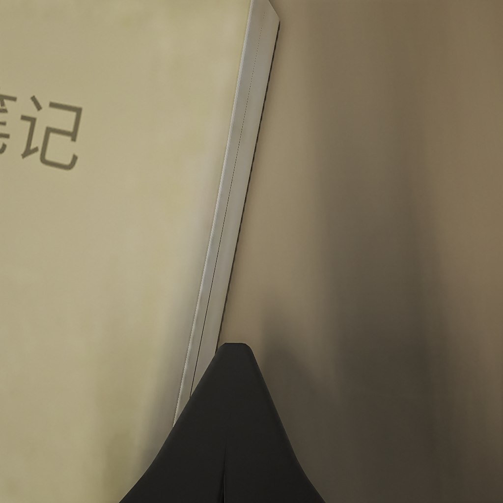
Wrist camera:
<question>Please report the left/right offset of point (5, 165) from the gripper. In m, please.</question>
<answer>Left 0.059 metres</answer>
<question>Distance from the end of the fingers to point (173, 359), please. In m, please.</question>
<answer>0.030 metres</answer>
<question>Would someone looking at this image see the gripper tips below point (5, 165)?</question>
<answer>Yes</answer>
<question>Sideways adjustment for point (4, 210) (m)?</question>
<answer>Left 0.059 metres</answer>
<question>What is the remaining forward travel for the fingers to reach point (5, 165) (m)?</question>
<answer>0.059 metres</answer>
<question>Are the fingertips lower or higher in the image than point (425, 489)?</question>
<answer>Higher</answer>
